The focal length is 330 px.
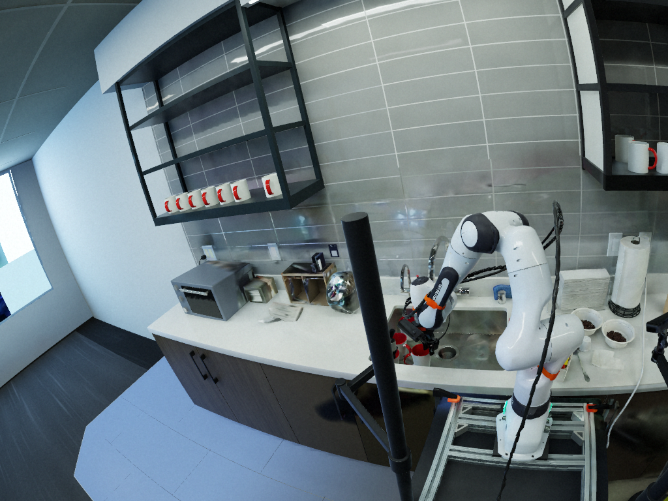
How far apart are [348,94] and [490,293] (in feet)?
3.77

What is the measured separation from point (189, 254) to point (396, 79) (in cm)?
190.5

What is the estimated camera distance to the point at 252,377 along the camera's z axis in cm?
161.7

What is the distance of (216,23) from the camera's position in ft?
3.96

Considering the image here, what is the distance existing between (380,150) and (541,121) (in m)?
0.71

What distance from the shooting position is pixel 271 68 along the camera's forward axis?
128.7 centimetres

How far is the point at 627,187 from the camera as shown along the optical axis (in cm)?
76.5

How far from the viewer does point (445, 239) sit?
135.7 cm

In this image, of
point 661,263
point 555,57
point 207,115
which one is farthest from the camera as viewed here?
point 207,115

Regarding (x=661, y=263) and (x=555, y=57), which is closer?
(x=555, y=57)

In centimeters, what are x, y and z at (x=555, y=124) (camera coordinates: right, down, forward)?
(88.4, -50.1, 105.6)

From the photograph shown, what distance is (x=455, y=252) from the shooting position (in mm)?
957

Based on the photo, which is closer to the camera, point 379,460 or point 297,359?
point 297,359

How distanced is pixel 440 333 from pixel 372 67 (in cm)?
130.0

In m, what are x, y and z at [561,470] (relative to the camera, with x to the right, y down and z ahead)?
(0.659, 0.637, 0.650)

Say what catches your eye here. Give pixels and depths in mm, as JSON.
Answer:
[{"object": "cupboard door", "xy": [258, 405], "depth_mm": 1748}, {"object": "toaster oven", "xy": [212, 299], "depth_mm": 1788}, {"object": "paper towel roll", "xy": [630, 293], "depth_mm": 996}, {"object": "white bowl", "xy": [631, 333], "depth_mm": 908}]

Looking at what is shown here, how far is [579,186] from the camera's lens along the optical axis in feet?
3.63

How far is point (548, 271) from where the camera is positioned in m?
0.69
